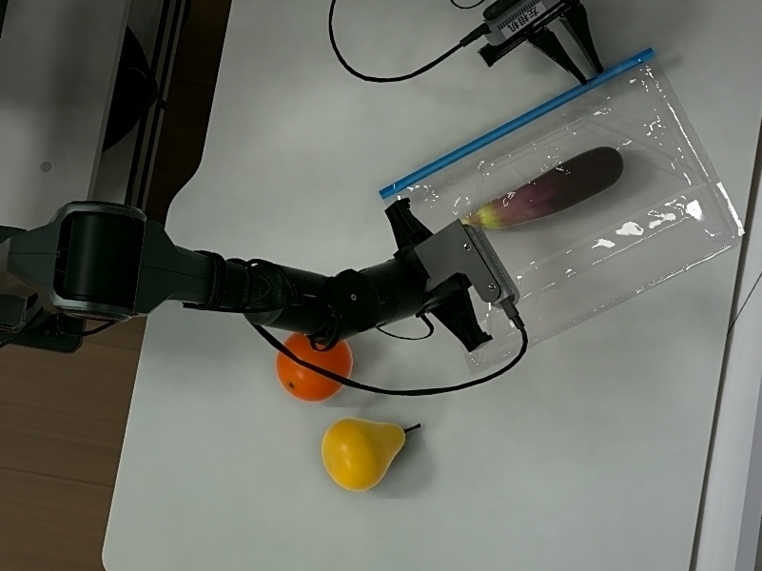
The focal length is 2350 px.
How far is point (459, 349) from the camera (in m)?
2.423
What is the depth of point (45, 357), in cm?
318.8
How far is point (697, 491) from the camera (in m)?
2.394
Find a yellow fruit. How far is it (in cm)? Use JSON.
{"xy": [353, 451], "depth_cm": 234.1}
